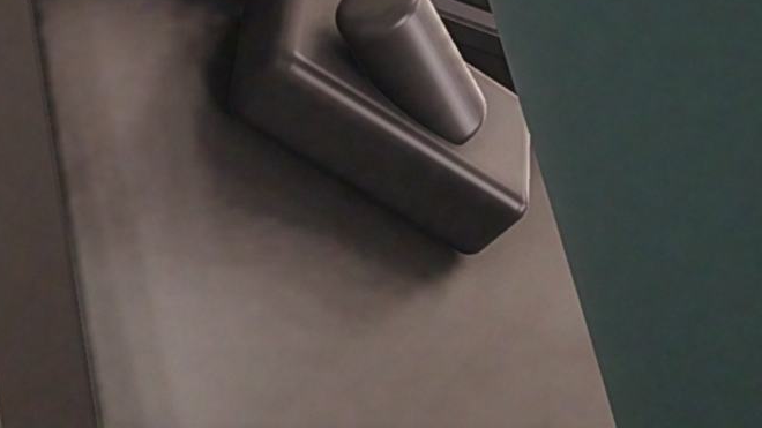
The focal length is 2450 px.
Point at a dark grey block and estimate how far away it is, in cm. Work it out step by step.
Location: (382, 129)
Edges: (248, 0), (528, 170)
Span in pixels = √((528 - 248)² + (170 - 0)²) = 328 px
Actual span ≈ 6.6 cm
Depth = focal length · actual span / span in pixels = 2450 · 6.6 / 328 = 49.3 cm
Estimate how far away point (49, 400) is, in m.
0.416
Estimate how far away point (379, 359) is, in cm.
45.9
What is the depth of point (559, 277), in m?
0.513
